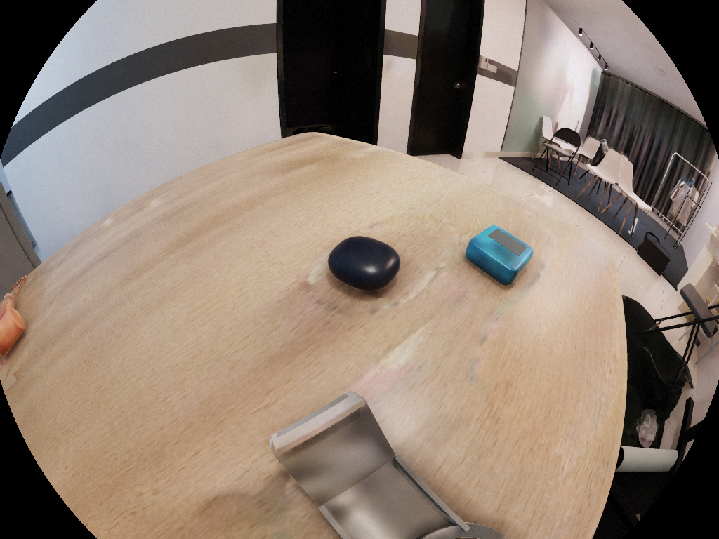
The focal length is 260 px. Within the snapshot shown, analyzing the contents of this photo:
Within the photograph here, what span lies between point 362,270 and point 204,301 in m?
0.132

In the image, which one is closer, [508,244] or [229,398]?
[229,398]

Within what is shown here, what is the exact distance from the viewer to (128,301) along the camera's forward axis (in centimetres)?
17.6

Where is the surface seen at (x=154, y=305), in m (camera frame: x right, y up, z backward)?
(-0.181, -0.032, -0.177)

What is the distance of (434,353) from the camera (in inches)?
6.44

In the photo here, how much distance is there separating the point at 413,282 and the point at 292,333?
0.105 metres

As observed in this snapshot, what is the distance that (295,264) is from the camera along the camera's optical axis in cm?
22.2

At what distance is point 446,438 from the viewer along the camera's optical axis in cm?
12.1

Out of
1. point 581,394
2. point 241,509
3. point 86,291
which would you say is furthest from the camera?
point 86,291

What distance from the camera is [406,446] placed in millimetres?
118

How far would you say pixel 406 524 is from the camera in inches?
3.19

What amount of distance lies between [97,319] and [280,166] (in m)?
0.347

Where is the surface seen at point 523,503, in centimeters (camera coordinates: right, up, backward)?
(9.4, -13.5, -8.3)

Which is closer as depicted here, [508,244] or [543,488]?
[543,488]

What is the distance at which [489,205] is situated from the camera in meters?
0.327

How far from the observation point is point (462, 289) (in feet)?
0.681

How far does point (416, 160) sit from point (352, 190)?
0.184m
